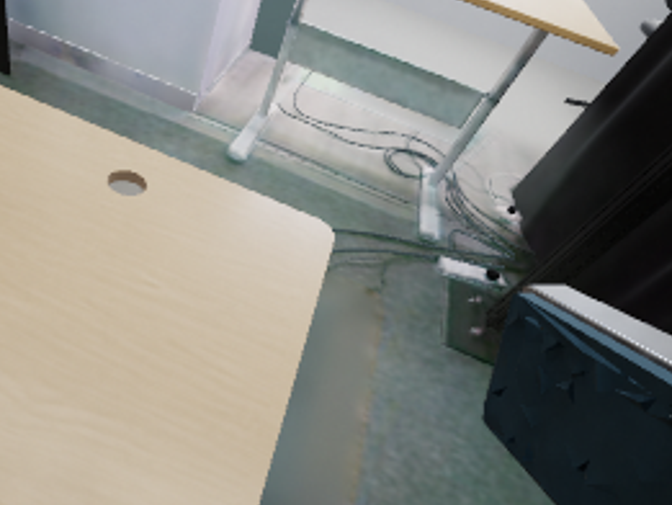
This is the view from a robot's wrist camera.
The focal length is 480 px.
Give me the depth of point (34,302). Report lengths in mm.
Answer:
363 millimeters
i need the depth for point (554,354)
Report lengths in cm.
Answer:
7.1 centimeters
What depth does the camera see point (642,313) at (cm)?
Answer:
156.0 centimeters
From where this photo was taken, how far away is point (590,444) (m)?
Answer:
0.064 meters
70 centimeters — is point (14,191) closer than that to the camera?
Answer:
Yes
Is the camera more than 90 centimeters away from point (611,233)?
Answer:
Yes
